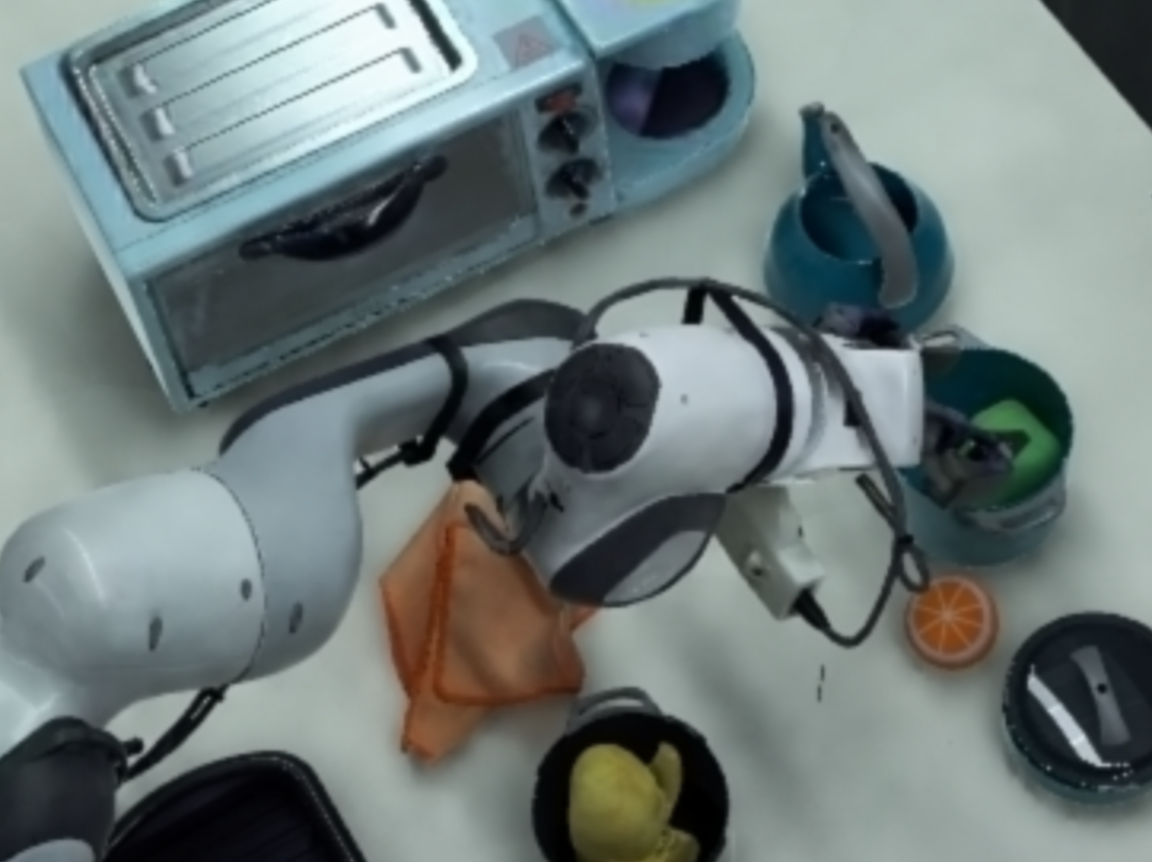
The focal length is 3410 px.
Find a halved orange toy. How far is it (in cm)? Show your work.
Pixel: (937, 625)
Edge pixels: (918, 655), (984, 588)
Span in the image = √((984 - 918)² + (655 - 588)²) = 94 px
Actual span ≈ 5.7 cm
Distance = focal length · actual span / span in the image = 3410 · 5.7 / 94 = 206.8 cm
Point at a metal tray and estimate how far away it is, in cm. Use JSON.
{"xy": [192, 132], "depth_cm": 211.0}
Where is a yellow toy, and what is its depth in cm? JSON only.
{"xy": [628, 812], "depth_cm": 191.8}
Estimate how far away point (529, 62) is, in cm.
210.3
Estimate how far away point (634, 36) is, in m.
2.104
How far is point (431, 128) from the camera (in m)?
2.082
